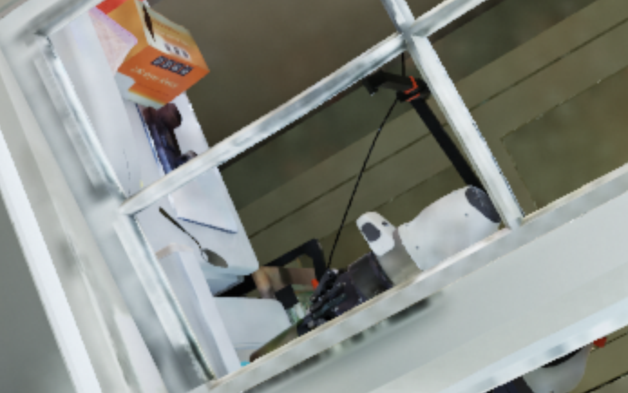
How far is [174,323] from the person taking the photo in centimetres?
171.1

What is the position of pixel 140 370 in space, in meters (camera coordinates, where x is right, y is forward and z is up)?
(-0.206, 1.684, -0.206)

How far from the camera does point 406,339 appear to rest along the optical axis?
55.69 inches

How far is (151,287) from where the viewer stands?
171.8 cm

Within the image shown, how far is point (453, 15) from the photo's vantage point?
157.9 centimetres

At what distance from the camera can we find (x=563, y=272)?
135.7cm

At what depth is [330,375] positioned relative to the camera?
144.4cm

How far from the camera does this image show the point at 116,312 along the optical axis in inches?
67.01

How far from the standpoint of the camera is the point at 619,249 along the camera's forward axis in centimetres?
133.8

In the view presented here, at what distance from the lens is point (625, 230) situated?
1336 millimetres
